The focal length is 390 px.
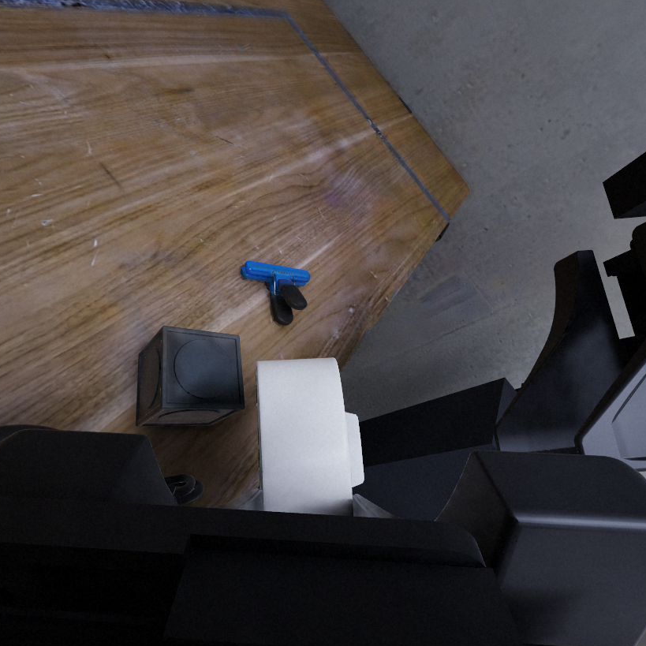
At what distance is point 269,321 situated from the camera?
1.219ft

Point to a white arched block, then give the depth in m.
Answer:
[309,471], 0.137 m

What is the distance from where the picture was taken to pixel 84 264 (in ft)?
0.908

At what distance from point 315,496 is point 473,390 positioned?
0.585 m

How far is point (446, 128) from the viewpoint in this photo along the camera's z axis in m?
0.876

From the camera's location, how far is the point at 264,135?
19.32 inches

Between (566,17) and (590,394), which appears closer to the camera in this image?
(590,394)

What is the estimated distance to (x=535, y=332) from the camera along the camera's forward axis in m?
1.019

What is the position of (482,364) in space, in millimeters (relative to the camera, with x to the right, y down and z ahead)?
(437, 111, 1131)

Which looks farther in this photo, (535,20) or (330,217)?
(535,20)

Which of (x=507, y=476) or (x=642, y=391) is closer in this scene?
(x=507, y=476)

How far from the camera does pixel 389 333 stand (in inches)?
48.07

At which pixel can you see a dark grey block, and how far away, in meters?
(191, 378), 0.241 meters

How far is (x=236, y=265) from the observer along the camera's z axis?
373mm

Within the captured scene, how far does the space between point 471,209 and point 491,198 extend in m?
0.048

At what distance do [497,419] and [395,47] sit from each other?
784 mm

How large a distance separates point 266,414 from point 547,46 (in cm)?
91.8

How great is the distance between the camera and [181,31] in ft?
1.535

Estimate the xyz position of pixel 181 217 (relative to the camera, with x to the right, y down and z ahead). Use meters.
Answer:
(-0.134, -0.100, 0.353)
